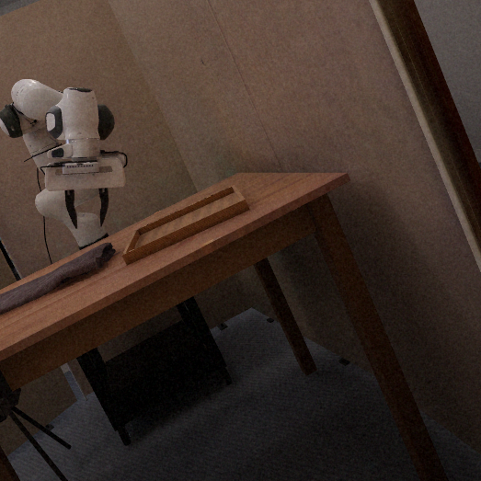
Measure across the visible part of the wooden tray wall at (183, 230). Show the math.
True size: about 27.2 cm
Opposite edges: (127, 256), (242, 204)
Size in the image = sqrt((242 - 127)^2 + (256 - 204)^2) = 126 px
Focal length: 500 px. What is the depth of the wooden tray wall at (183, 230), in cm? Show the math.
Depth = focal length * true size / size in the image = 500 * 27.2 / 126 = 107.9 cm
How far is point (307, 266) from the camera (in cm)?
159.5
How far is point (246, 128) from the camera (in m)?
1.528
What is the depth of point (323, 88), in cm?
99.9
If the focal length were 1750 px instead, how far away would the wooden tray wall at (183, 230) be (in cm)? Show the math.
Depth = focal length * true size / size in the image = 1750 * 27.2 / 126 = 377.8 cm
